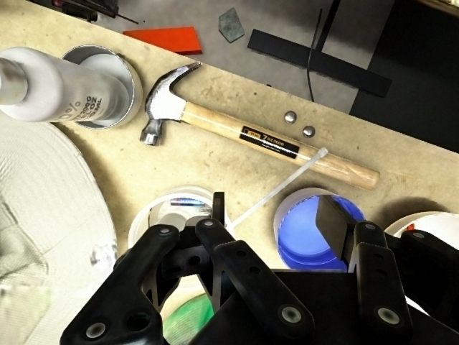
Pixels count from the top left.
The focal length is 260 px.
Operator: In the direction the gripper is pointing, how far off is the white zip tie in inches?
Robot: 4.4 in
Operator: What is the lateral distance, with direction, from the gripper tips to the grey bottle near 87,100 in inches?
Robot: left by 5.6 in
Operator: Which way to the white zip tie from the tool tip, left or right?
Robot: right
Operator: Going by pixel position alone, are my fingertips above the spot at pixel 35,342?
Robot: yes
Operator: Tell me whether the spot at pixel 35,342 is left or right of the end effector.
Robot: left
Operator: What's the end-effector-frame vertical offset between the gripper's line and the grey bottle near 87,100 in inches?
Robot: up by 2.3 in
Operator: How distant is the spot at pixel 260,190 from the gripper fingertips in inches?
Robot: 6.9 in
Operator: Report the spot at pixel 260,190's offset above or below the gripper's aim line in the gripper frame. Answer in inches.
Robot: down by 2.4 in
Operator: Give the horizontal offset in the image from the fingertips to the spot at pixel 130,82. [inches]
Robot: left by 5.5 in
